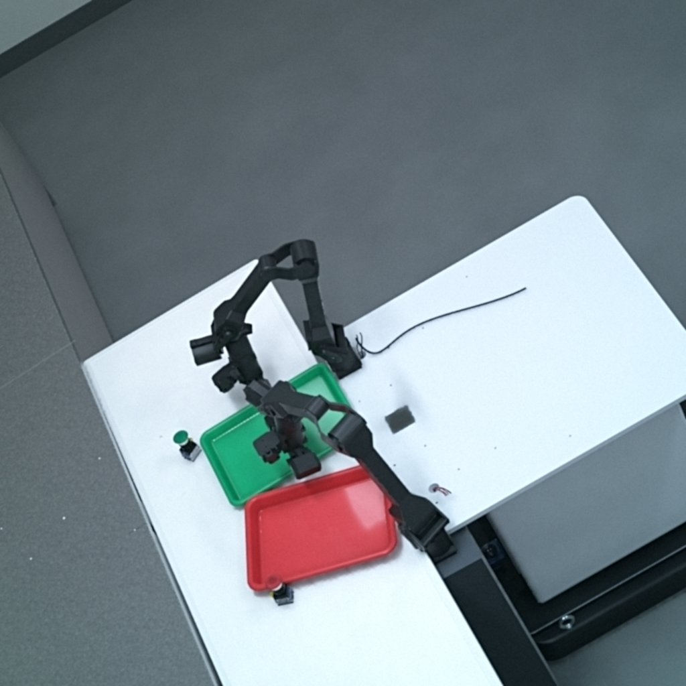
What depth would a depth sensor at the camera report for the surface at column 99, row 591? No need to be exact. Don't use digits.
Answer: four hundred thirty-two centimetres
What's the depth to the green button seen at column 191, row 449? No need to be exact. Don't use digits.
Answer: four hundred fifty-six centimetres
Need depth of the red button seen at column 277, row 593 from the camera. No need to be exact. Don't use digits.
Answer: four hundred twenty centimetres
What's the range from the camera to the surface at column 179, row 393? No need to be exact. Don't use digits.
Answer: four hundred seventy-four centimetres
